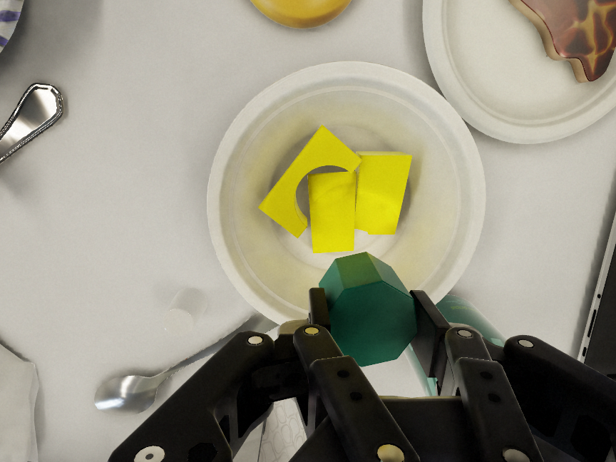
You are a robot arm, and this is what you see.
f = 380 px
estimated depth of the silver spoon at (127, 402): 12 in
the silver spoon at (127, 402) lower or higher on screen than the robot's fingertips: lower
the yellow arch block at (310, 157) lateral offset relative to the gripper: 1 in left
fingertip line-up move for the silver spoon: 7 in left / 5 in down
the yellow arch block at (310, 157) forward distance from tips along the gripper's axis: 3 in
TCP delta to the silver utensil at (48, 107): 7 in left / 3 in up / 4 in forward
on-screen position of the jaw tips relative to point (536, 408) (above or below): above
